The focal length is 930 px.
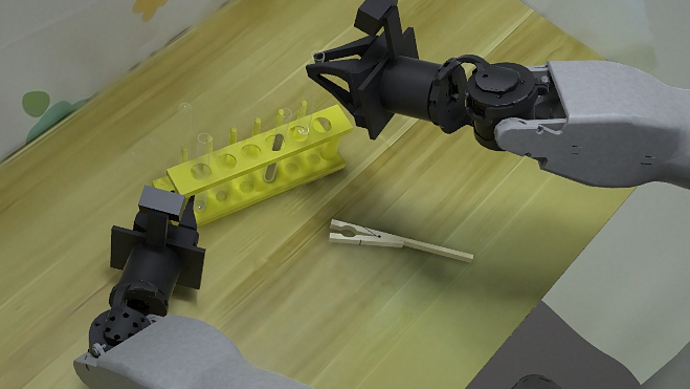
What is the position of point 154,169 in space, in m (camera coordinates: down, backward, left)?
(-0.031, -1.149, 0.236)

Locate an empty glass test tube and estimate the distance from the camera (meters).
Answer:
(309, 100), 1.013 meters

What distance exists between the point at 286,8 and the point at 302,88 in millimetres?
144

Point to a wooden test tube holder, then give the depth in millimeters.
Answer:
(381,236), 1136 millimeters

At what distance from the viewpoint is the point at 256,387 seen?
0.75 metres

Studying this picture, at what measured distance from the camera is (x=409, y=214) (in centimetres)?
117.1

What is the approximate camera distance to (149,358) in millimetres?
820

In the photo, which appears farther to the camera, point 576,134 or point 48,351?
point 48,351

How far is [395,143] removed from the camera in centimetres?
122.7

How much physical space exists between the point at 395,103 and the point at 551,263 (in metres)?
0.38

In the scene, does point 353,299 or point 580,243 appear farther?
point 580,243

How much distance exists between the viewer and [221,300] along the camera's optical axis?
3.508ft

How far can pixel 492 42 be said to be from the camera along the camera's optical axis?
135.0 centimetres

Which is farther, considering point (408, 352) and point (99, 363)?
point (408, 352)

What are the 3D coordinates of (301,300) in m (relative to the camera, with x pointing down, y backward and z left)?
(0.124, -1.085, 0.052)

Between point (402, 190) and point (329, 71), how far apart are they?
289 mm

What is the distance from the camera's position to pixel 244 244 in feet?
3.65

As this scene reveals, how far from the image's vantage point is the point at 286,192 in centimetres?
116.0
